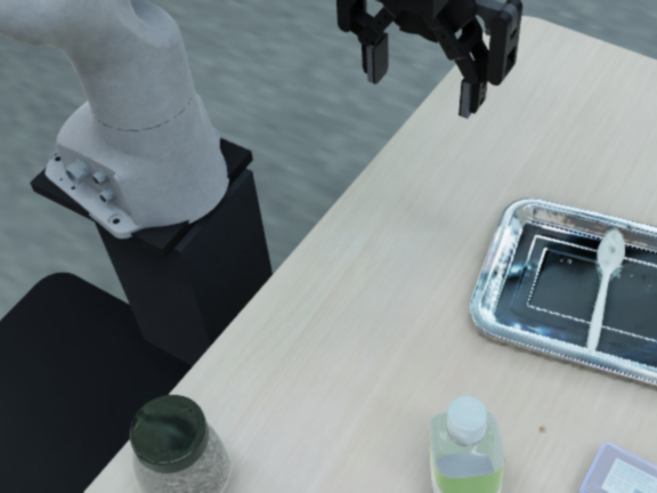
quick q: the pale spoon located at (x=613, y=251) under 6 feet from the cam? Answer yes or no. yes
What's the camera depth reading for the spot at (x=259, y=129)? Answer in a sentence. Relative to the camera, the spot at (x=259, y=129) sits at a depth of 7.0 feet.
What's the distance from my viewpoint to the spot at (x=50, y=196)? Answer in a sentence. The spot at (x=50, y=196) lies at roughly 3.5 feet from the camera.
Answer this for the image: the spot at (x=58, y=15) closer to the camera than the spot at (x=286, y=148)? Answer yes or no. yes
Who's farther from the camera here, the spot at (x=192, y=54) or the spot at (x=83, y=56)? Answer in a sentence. In this photo, of the spot at (x=192, y=54) and the spot at (x=83, y=56), the more distant one is the spot at (x=192, y=54).
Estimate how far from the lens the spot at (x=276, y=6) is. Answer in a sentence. In this image, the depth of the spot at (x=276, y=6) is roughly 8.0 feet.
